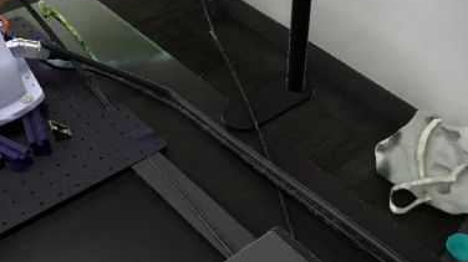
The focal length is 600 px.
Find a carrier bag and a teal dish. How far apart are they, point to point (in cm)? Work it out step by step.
Carrier bag: pixel (448, 185), depth ≈ 181.8 cm
Teal dish: pixel (457, 247), depth ≈ 173.3 cm
Difference in the image plane ≈ 18.0 cm
Depth difference = 181.8 - 173.3 = 8.5 cm
Total distance = √(difference in the image plane² + depth difference²) = √(18.0² + 8.5²) = 19.9 cm
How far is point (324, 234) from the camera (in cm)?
75.5
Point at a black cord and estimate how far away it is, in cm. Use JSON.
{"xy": [298, 196], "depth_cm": 77.2}
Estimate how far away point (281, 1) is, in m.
2.312
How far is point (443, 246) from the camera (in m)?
1.757
